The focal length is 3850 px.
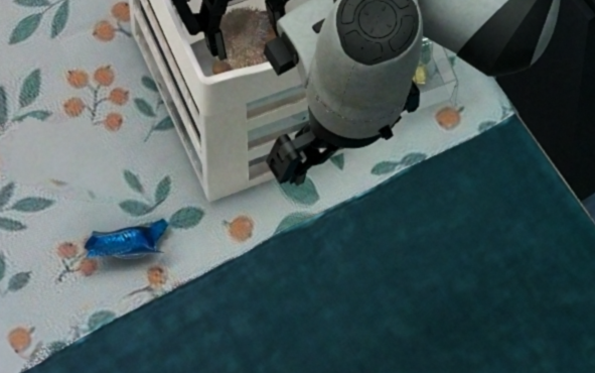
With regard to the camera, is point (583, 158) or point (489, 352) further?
point (583, 158)

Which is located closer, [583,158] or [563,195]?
[563,195]

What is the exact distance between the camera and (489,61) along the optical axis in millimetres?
3254

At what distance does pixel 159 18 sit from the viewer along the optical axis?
3718mm

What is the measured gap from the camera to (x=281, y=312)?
3791 millimetres

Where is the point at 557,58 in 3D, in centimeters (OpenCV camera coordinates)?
(27.5, -13.5, 408.4)

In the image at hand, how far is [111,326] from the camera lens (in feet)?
12.417

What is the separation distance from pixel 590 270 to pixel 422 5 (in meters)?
0.635

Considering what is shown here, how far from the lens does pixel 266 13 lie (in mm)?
3704

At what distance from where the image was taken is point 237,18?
3677 millimetres

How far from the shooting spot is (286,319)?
12.426 ft

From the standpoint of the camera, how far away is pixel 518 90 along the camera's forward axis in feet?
13.928

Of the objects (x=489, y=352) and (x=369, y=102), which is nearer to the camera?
(x=369, y=102)

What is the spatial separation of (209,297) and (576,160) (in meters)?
0.598

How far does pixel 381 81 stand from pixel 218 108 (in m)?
0.485

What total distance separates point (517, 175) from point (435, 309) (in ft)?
0.560

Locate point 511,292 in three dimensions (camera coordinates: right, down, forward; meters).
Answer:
(0.211, 0.105, 3.799)
